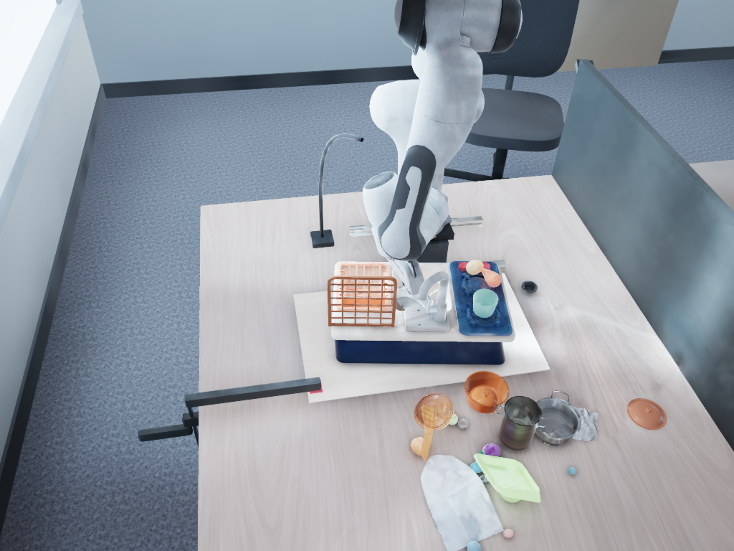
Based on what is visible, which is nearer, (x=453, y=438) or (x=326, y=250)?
(x=453, y=438)

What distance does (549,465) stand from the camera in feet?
4.20

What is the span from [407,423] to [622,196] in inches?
32.35

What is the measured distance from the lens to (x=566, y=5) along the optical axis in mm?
2796

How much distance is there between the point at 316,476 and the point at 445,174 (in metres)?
2.23

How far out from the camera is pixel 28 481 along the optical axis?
2.03 m

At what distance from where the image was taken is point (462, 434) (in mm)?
1329

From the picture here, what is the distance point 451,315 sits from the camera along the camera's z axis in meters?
1.43

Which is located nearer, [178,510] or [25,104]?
[178,510]

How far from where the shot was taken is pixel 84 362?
7.851 ft

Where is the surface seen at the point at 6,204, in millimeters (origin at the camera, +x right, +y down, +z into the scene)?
(-1074, -213, 1933)

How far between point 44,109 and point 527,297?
6.177 feet

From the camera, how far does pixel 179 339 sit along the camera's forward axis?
2487 mm

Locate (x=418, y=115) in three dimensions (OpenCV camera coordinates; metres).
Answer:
(0.091, -0.284, 1.153)

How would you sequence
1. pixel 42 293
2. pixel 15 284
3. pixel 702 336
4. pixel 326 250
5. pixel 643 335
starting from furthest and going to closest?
pixel 42 293 → pixel 15 284 → pixel 326 250 → pixel 643 335 → pixel 702 336

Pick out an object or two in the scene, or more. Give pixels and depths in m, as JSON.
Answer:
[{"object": "green tray", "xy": [519, 484], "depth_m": 1.221}, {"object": "orange disc", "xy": [652, 414], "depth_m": 1.361}, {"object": "green cup", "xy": [481, 305], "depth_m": 1.378}, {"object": "silver pot", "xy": [565, 430], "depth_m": 1.338}, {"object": "tall pot", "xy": [522, 429], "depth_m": 1.248}]

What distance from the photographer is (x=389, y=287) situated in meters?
1.48

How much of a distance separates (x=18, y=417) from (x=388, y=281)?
1418 millimetres
